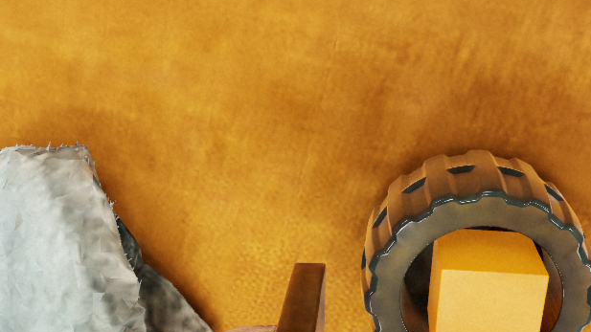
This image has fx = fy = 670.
forward reach from fingertips to the spot at pixel (x=408, y=272) - 16 millimeters
the spot at pixel (x=408, y=272) lateral displacement from the fingertips - 17 millimeters to the left
wrist-cam fingertip alignment to the spot at pixel (x=193, y=45) - 75 millimeters to the left, then 59 millimeters up
the spot at pixel (x=193, y=45) depth estimate - 176 millimeters
